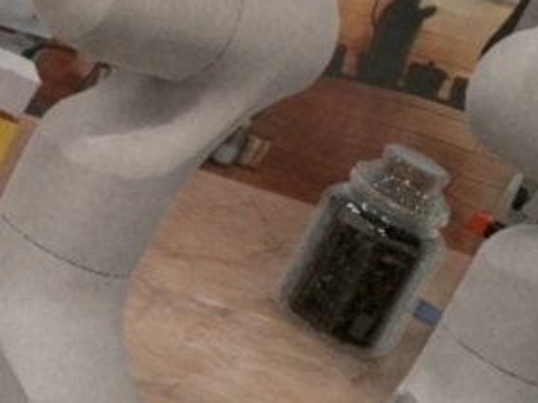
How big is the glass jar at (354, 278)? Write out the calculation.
True size ≈ 13.8 cm
Opposite edges: (321, 342), (395, 203)
Size in pixels = √((395 - 321)² + (342 - 203)²) = 157 px
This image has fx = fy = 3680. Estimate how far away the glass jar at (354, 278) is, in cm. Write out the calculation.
Depth = focal length × true size / size in pixels = 3680 × 13.8 / 157 = 323.5 cm
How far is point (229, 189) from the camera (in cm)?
353.7
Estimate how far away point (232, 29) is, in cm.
254.6
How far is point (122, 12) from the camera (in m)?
2.488
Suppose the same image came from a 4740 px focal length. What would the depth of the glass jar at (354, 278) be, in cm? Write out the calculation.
Depth = focal length × true size / size in pixels = 4740 × 13.8 / 157 = 416.6 cm
